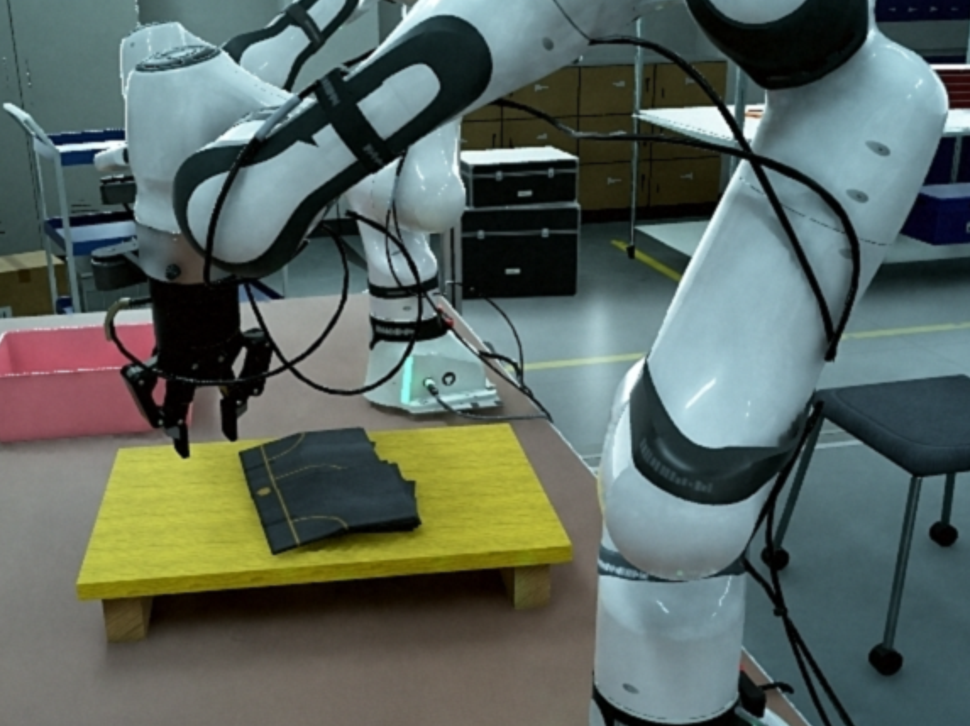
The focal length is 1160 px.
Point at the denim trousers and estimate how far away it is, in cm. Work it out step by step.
Location: (295, 495)
Opposite edges: (254, 499), (401, 473)
Size in the image = sqrt((401 - 254)**2 + (499 - 473)**2) = 149 px
Actual size ~ 17.5 cm
Distance = focal length * actual size / size in the image = 1160 * 17.5 / 149 = 136.2 cm
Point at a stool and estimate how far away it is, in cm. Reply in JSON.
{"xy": [931, 423], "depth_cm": 249.4}
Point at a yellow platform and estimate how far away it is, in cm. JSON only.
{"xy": [188, 539], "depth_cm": 128.0}
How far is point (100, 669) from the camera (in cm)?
119.7
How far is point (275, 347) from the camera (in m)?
1.038
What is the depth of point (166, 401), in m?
1.038
